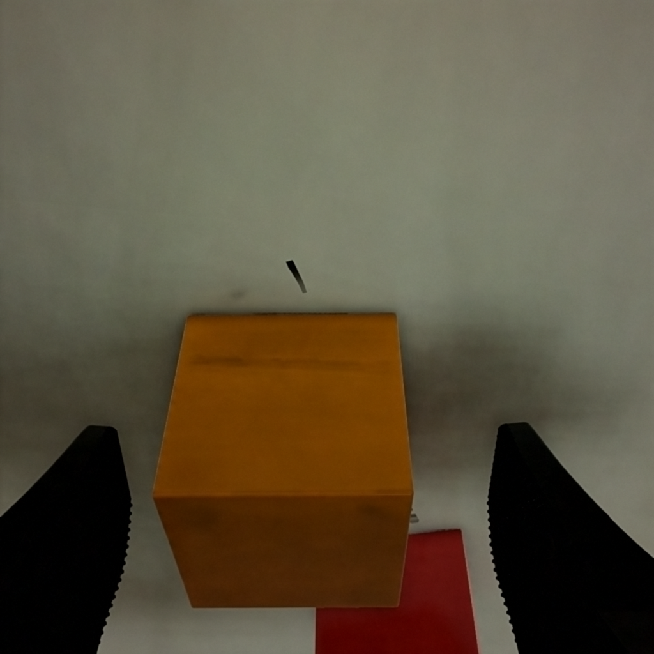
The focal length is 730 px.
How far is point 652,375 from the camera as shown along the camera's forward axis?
15.1cm

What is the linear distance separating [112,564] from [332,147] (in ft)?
0.276

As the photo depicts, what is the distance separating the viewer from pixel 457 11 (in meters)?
0.099

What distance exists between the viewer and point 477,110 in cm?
10.9

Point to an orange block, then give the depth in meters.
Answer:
(303, 488), 0.111 meters

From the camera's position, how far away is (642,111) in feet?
0.357

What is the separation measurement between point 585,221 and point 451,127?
0.031 meters

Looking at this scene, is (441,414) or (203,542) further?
(441,414)

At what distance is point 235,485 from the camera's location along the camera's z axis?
0.112 metres

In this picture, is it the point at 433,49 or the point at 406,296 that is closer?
the point at 433,49

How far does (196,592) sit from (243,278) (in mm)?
58

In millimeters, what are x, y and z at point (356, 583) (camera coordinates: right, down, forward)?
(5, 46, 131)

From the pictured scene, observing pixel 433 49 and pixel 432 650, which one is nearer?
pixel 433 49

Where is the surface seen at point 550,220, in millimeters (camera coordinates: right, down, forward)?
(38, -18, 123)

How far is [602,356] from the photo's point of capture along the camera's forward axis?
0.147m

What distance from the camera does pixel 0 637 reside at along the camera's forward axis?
0.089m

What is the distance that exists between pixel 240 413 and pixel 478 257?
0.050m

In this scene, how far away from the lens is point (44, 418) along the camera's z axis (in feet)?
0.532
